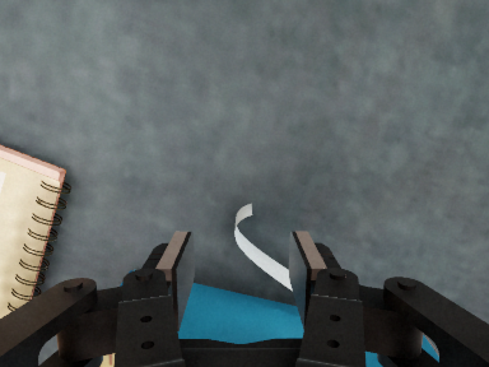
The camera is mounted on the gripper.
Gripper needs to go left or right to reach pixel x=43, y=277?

left

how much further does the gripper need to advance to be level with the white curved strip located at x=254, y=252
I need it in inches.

1.2 in

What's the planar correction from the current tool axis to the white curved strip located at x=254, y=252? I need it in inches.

right 0.2 in, down 0.4 in

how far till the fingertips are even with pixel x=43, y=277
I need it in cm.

3.8 cm

